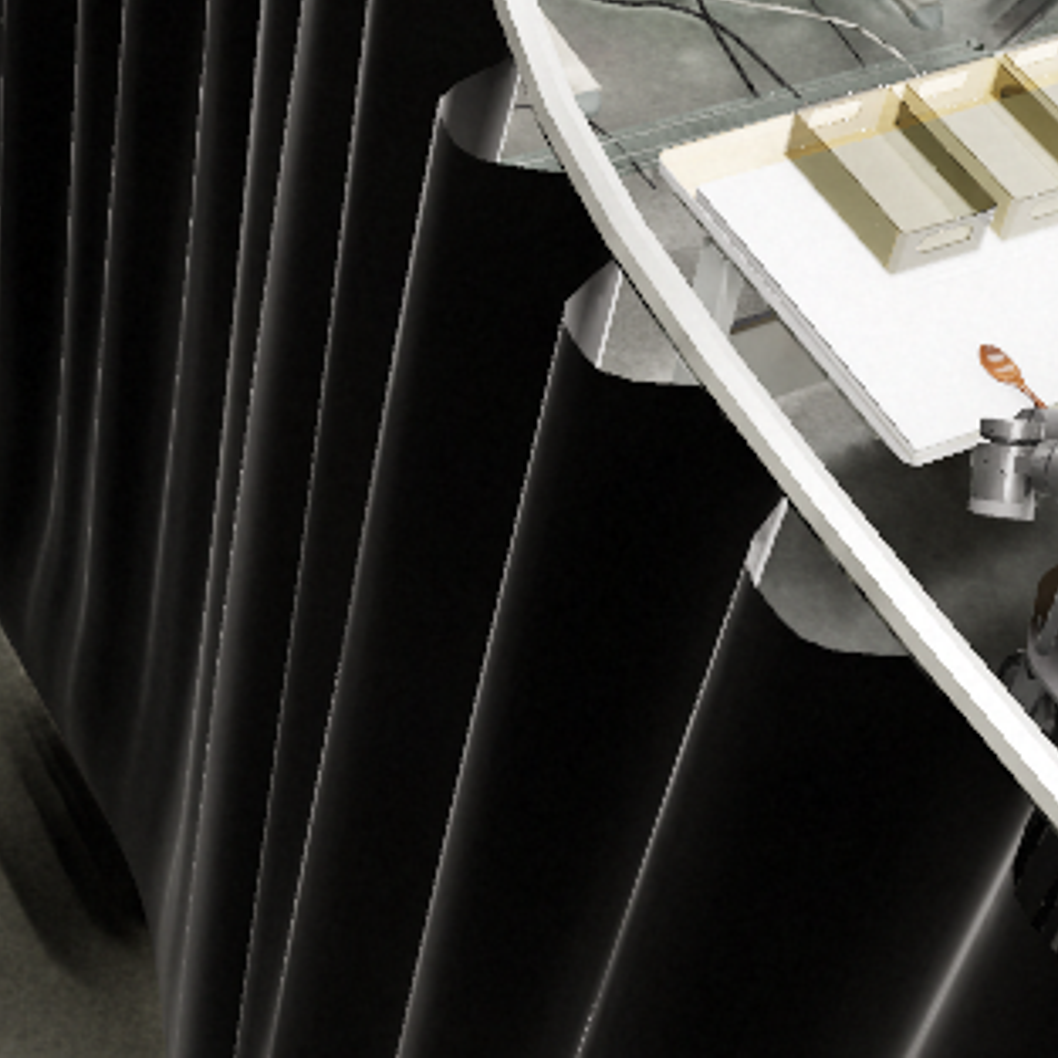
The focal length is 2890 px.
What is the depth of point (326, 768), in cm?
197.5
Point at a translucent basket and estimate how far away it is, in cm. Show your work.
Pixel: (883, 180)
Edge pixels: (815, 101), (959, 256)
Apparent size = sqrt((959 - 815)^2 + (256 - 101)^2) = 212 px
Real size: about 28.2 cm
Depth = focal length * real size / apparent size = 2890 * 28.2 / 212 = 384.4 cm
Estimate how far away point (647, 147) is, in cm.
471.3
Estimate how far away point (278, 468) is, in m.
2.233
